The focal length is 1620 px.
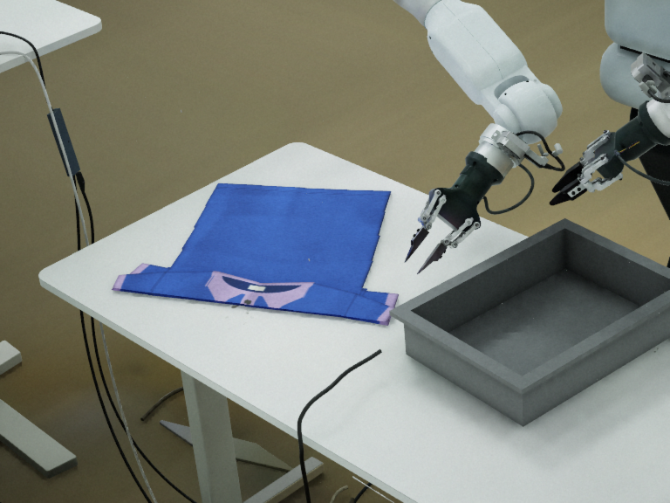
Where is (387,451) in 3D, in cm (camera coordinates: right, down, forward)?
(7.2, 27.3, 221.1)

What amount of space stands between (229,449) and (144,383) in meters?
0.616

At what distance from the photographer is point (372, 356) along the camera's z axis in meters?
2.349

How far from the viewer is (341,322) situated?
2.490 m

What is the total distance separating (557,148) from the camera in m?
2.419

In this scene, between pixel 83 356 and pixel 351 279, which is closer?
pixel 351 279

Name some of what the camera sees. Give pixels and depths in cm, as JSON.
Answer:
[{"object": "tub", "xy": [470, 317], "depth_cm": 245.4}, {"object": "polo shirt", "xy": [255, 238], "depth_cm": 271.7}]

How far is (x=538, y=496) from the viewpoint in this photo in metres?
2.106

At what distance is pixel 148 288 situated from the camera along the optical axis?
2.604 metres

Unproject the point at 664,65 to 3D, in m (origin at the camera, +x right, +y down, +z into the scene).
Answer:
(0.534, -0.301, 2.626)

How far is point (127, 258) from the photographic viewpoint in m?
2.708

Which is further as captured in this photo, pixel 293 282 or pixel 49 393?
pixel 49 393

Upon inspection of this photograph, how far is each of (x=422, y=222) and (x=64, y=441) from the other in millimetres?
1340

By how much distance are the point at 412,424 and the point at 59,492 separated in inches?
52.00

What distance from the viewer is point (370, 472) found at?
2.176 metres

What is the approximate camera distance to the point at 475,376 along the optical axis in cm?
227.7

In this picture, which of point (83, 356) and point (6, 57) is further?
point (83, 356)

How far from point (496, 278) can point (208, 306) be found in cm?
45.8
